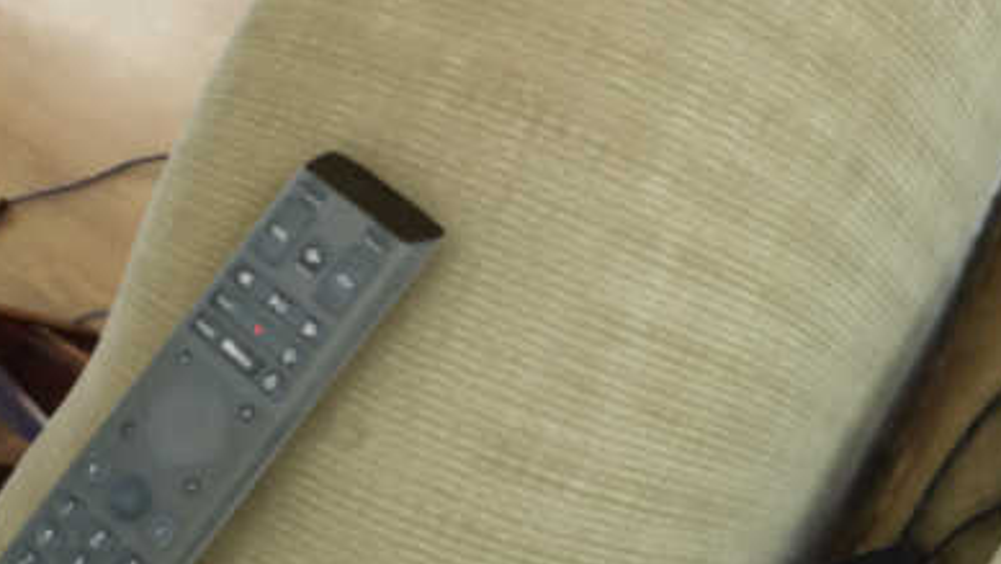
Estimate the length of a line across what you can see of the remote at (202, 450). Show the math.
Physical size ≈ 4.6 cm
Endpoints: (126, 391), (249, 486)
Apparent size = √((249 - 126)² + (486 - 391)²) = 155 px
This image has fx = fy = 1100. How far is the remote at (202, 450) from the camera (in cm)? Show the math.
Distance = focal length × physical size / apparent size = 1100 × 4.6 / 155 = 32.6 cm
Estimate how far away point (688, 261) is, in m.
0.34
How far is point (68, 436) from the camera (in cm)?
39.5
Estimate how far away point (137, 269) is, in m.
0.40
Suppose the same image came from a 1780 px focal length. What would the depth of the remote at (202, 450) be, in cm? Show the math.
Distance = focal length × physical size / apparent size = 1780 × 4.6 / 155 = 52.8 cm
